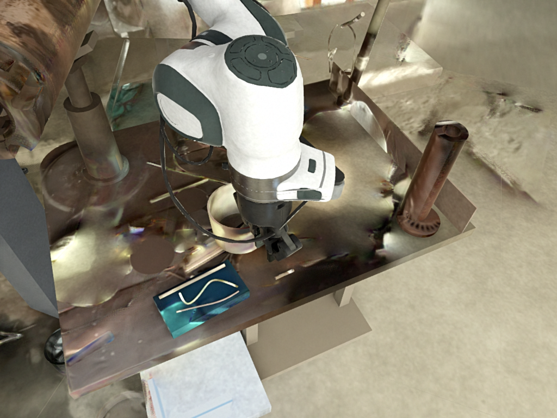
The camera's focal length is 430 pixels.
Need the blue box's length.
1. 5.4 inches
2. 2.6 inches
1.
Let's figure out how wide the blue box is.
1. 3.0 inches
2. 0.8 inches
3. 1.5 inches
1.
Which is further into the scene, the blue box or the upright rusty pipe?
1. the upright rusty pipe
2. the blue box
1.
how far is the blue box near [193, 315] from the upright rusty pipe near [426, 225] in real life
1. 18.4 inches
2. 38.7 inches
1.
